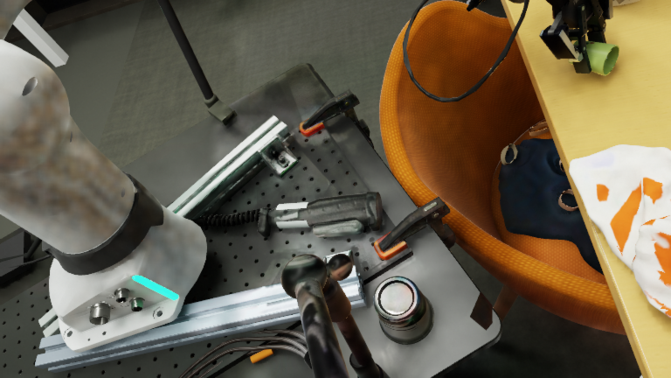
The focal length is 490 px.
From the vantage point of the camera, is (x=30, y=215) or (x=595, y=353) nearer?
(x=30, y=215)

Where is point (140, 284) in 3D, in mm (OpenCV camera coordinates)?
(-234, 115, 587)

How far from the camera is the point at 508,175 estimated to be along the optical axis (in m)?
1.025

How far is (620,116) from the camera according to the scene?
2.301 ft

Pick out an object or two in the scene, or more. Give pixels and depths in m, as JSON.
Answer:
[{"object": "metal cup", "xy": [408, 317], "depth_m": 0.533}]

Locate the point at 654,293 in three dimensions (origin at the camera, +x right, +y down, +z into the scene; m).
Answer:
(0.343, 0.112, 0.526)

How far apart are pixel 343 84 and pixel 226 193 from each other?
1345mm

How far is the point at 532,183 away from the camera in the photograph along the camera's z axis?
0.988 metres

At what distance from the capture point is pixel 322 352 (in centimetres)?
29.4

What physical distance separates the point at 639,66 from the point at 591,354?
2.551ft

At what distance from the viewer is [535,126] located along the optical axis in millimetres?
1083

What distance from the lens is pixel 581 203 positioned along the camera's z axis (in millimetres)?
655

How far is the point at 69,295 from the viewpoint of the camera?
58.7cm

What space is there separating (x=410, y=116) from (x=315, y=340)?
597 millimetres

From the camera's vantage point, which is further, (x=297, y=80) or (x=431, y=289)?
(x=297, y=80)

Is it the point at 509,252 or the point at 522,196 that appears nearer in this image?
the point at 509,252

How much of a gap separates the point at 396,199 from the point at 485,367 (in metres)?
0.784

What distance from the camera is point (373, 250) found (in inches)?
25.50
